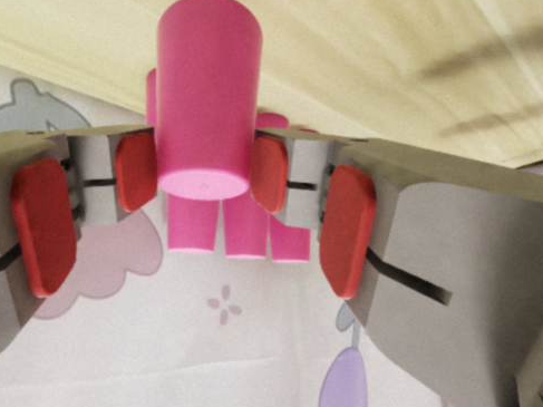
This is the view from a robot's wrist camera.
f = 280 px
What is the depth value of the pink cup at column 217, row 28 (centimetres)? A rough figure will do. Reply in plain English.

Estimated at 12 centimeters.

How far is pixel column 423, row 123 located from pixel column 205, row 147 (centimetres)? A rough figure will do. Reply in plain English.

approx 36 centimeters

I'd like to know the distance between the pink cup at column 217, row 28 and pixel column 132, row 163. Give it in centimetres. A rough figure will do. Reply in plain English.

Around 7 centimeters.

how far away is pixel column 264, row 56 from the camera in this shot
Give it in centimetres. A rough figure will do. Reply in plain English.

The camera is 26 centimeters from pixel column 264, row 56.

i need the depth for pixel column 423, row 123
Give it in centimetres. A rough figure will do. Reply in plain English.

39 centimeters from the camera.

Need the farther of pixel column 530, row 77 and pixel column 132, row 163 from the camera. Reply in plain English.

Pixel column 530, row 77 is the more distant one.

